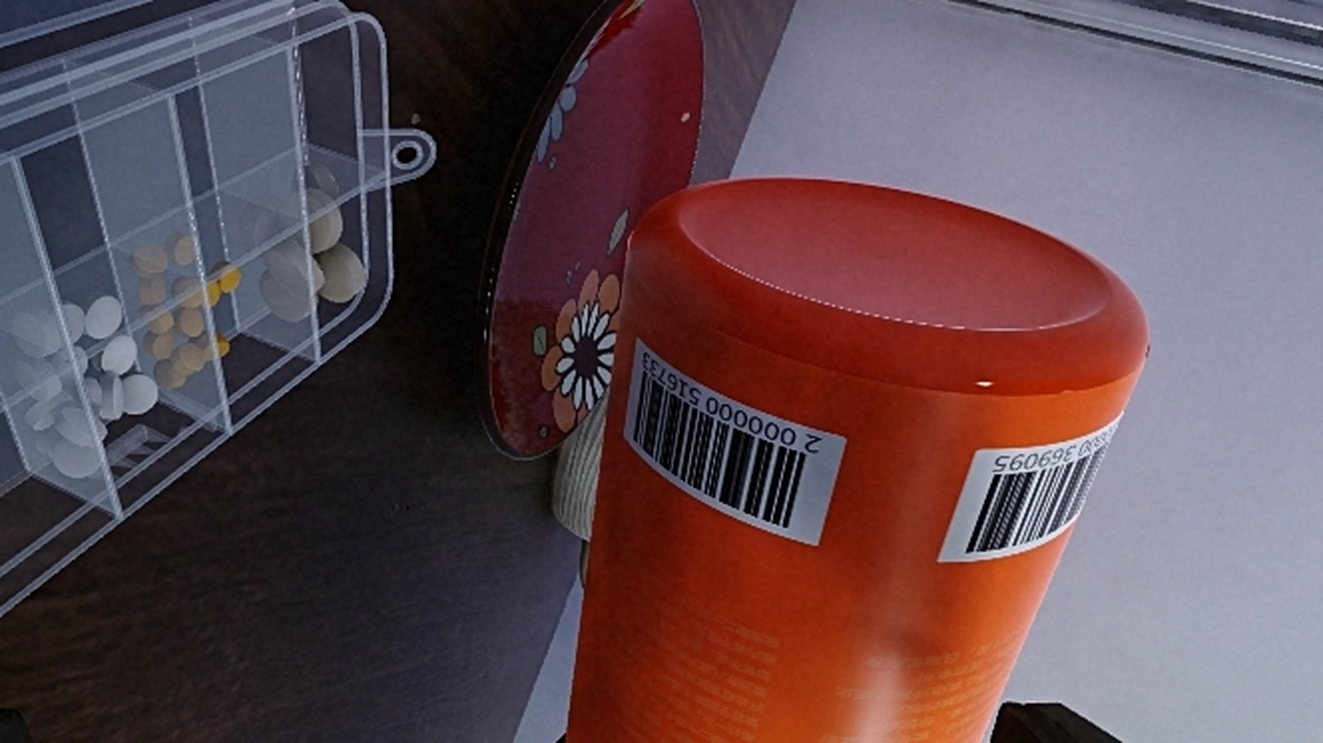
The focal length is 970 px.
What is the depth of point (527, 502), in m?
0.412
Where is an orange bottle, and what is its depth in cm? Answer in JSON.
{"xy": [744, 624], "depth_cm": 9.6}
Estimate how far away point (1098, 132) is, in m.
0.538
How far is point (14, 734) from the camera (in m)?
0.085
